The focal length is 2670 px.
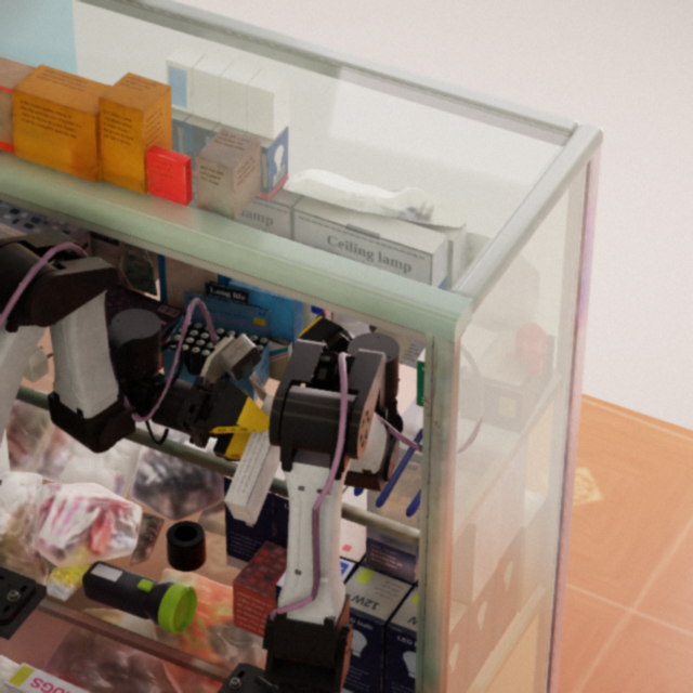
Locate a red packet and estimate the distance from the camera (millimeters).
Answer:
(160, 166), 2902 millimeters

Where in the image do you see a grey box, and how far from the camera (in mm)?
[222, 159], 2870 mm

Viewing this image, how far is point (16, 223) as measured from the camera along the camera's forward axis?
3281 millimetres

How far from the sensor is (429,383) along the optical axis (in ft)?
9.317

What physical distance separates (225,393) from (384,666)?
1.532 feet

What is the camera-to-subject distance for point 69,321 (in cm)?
291.6

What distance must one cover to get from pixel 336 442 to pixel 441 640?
0.541 m

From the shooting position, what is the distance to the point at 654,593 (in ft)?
13.500

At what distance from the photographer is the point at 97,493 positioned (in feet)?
11.496

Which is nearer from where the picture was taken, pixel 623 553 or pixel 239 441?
pixel 239 441

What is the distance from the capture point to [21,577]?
2994 mm

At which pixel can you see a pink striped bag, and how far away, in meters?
[72,518], 3.478 meters

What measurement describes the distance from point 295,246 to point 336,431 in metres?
0.315

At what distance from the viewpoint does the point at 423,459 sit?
291.4cm

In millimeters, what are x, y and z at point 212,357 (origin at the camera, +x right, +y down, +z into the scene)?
(-154, 13, 3073)

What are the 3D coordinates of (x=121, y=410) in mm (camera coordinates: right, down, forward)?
(-256, 73, 3044)

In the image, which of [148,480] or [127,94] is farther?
[148,480]

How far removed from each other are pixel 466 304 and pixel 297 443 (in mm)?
271

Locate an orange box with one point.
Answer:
[66, 130]

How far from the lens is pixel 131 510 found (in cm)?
350.2
